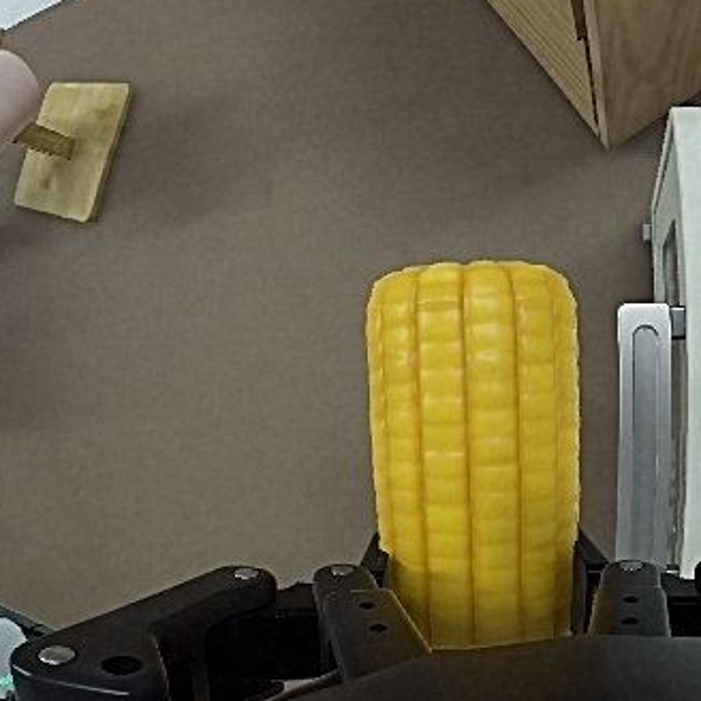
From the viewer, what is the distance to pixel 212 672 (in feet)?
0.342

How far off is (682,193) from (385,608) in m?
0.206

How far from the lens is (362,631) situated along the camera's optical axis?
0.080 metres

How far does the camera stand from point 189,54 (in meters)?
0.583

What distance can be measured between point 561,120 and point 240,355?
328 mm

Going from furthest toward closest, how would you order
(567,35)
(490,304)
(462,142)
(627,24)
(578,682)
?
1. (462,142)
2. (567,35)
3. (627,24)
4. (490,304)
5. (578,682)

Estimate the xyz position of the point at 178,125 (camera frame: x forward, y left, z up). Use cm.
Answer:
(58.2, 17.7, 22.0)

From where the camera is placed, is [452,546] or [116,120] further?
[116,120]

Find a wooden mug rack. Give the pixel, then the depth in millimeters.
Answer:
(56, 137), 607 millimeters

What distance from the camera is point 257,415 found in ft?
1.735

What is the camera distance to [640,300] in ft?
1.327

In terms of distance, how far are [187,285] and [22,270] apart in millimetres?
268

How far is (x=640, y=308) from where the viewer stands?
0.762 feet

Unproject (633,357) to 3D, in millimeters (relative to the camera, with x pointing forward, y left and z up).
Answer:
(233, -114, -4)

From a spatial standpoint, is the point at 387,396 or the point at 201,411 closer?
the point at 387,396

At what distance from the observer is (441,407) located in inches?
4.98

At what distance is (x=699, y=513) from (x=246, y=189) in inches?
17.85

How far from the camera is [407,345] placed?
5.18 inches
